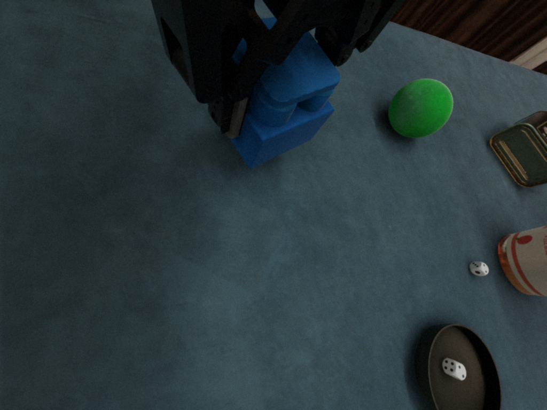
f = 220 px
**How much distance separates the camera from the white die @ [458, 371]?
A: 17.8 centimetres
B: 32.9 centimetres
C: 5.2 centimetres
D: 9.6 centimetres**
A

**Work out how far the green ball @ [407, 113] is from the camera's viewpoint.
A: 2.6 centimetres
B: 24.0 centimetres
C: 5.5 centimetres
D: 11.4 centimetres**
B

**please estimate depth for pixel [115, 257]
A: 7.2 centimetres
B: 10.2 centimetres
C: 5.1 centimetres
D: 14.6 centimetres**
D

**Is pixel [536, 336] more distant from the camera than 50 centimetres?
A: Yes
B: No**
B

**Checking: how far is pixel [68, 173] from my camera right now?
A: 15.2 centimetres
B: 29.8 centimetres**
A

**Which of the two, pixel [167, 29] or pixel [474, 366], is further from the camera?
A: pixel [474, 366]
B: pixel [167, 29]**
A

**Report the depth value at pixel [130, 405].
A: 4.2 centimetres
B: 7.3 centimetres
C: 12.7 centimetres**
C

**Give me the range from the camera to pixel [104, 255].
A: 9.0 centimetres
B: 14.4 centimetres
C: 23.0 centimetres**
B

